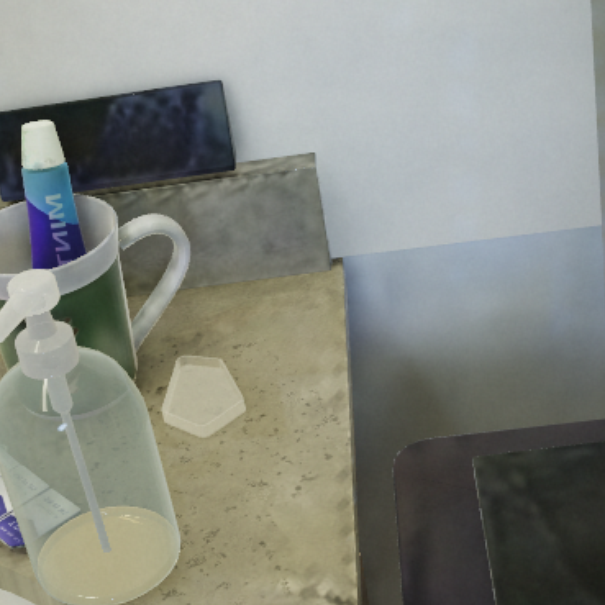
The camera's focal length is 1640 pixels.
<question>Report the depth difference of the spot at pixel 318,254 with respect to the clear soap pump bottle at 76,532. (Unit: centimeters) Just the number.</question>
<answer>26</answer>
<question>How far do you reckon the spot at pixel 318,254 is from the spot at pixel 486,571? (Unit: centimeters) Just the number.</question>
<answer>30</answer>
<question>Looking at this photo, what's the depth of the spot at pixel 230,284? (Unit: centimeters) Just the number.</question>
<answer>107</answer>
<question>Check which of the spot at pixel 90,207 and the spot at pixel 486,571 is farther from the camera.</question>
<answer>spot at pixel 90,207</answer>
<question>Depth to the spot at pixel 595,30, please. (Unit: centimeters) Just the number.</question>
<answer>106</answer>
<question>Let me check the distance from the spot at pixel 230,284 to the clear soap pump bottle at 76,532. (Unit: centimeters) Just the number.</question>
<answer>31</answer>
